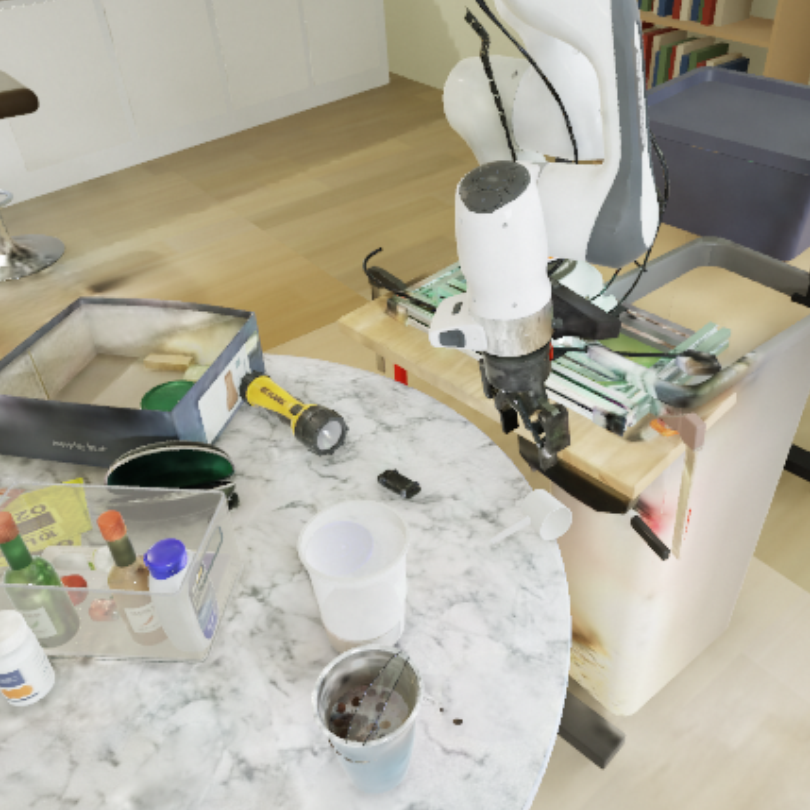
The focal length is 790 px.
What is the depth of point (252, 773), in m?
0.773
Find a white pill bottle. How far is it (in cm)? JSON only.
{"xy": [33, 665], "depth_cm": 81.4}
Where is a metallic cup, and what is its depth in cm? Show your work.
Location: (395, 690)
Edges: (367, 646), (367, 793)
Apparent size = 793 - 646 = 147 px
Real size ~ 13.8 cm
Distance from the camera = focal length * real size / apparent size = 790 * 13.8 / 147 = 74.2 cm
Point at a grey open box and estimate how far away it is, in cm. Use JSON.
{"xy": [21, 403], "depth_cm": 107.4}
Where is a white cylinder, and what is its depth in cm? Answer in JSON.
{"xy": [533, 508], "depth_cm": 100.5}
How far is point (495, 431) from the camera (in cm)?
231.3
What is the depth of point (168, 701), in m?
0.835
